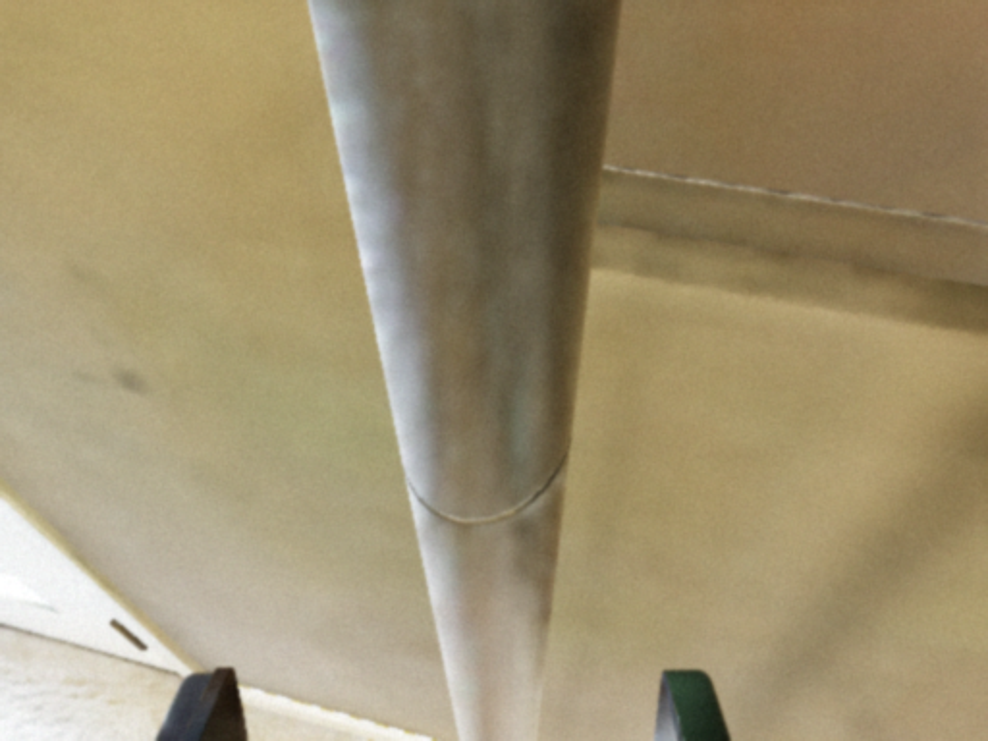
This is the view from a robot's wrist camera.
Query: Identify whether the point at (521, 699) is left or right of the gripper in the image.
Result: Right
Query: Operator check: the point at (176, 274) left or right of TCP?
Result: Left
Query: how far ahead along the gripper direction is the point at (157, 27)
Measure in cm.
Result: 21.9 cm
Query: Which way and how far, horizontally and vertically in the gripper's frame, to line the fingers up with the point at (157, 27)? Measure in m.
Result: Left by 0.109 m, then up by 0.083 m
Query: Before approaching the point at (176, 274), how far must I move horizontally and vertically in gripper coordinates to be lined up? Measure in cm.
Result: Left by 14.8 cm, then down by 3.2 cm
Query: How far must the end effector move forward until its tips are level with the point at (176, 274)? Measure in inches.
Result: 11.9 in
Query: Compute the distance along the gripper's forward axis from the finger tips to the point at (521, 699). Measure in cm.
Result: 1.0 cm
